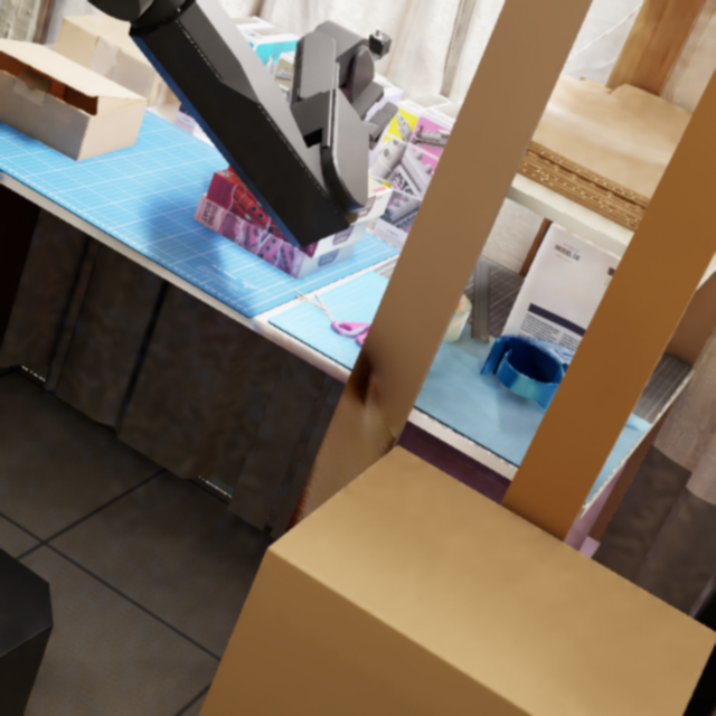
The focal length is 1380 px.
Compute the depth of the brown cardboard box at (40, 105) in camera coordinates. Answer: 1.93 m
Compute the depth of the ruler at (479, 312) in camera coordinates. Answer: 1.97 m
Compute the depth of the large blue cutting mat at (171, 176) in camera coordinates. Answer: 2.02 m
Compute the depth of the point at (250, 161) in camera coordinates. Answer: 1.52 m
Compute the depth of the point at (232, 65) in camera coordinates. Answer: 1.45 m
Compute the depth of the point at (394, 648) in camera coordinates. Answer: 1.33 m
